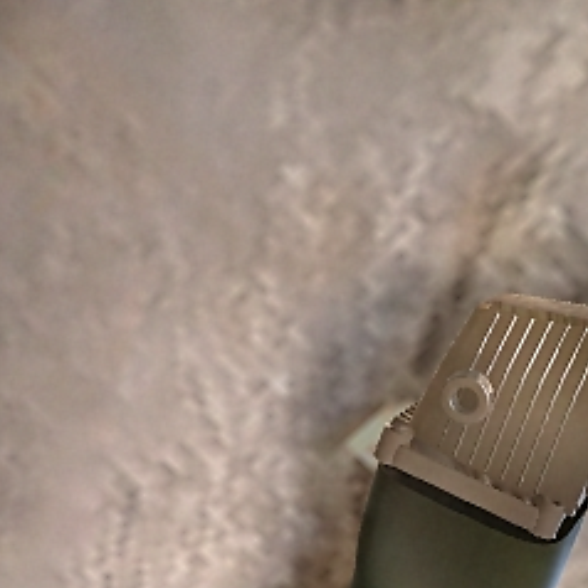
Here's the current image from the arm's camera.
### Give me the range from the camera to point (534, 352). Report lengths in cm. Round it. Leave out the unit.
34

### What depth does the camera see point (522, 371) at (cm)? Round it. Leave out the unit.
34

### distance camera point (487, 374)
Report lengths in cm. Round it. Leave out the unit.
35

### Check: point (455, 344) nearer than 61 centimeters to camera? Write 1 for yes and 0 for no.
1

